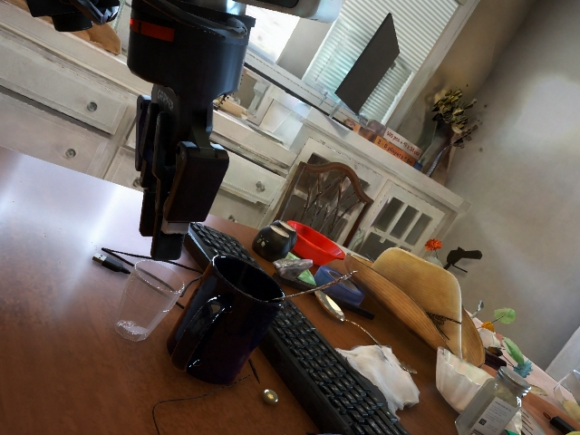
Depth of the small clear cup at (131, 318) from the viewer in cm?
44

I want to know how far the surface at (174, 401) is from the camera. (in cm)
41

Would the white napkin at (363, 362) be farther from the viewpoint than the dark blue mug at (206, 353)? Write 1 for yes and 0 for no.
1

Please tell me the depth of the straw hat at (426, 310) as seen from the camera. (in cm)
89

